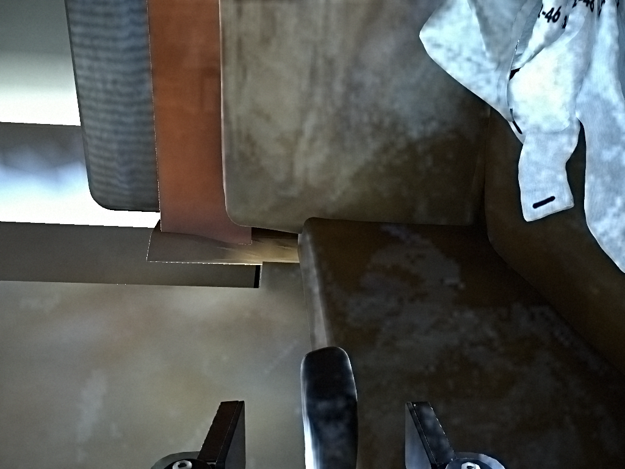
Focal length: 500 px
In this picture, how far from the camera is the black office chair near (323, 422)? -> The black office chair near (323, 422) sits about 16 cm away.
Estimate the distance between the camera and the pale cap near (449, 36). -> About 46 cm from the camera.
the depth at the spot at (489, 243)? -> That's 74 cm.
distance from camera to the spot at (577, 248)? -> Depth: 49 cm.
The spot at (140, 124) is how far from the camera? -> Looks like 103 cm.
depth of the spot at (102, 294) -> I'd say 91 cm.
Out of the spot at (365, 221) and the spot at (365, 40), which one is the farther away? -> I think the spot at (365, 221).
